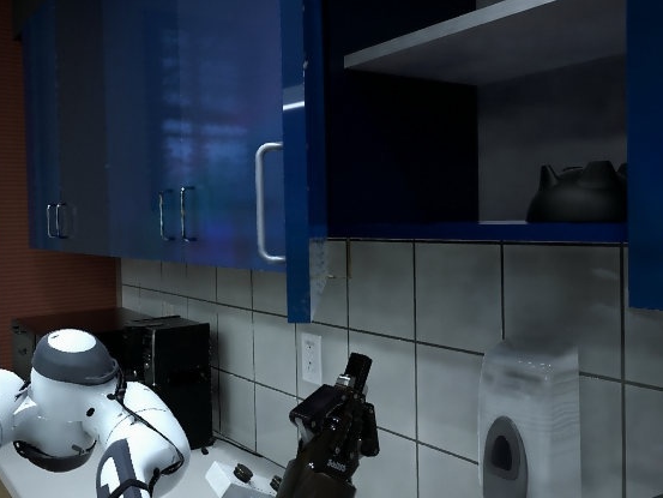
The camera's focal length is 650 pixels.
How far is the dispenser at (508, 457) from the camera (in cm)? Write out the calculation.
Physical size ≈ 7.1 cm
Edge pixels: (483, 457), (526, 457)
Size in the image = 526 - 483 = 43 px
Depth = focal length * physical size / size in the image = 650 * 7.1 / 43 = 107.3 cm
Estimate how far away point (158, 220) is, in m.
1.457
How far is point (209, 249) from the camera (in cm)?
125.8
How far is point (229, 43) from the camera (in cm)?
116.7
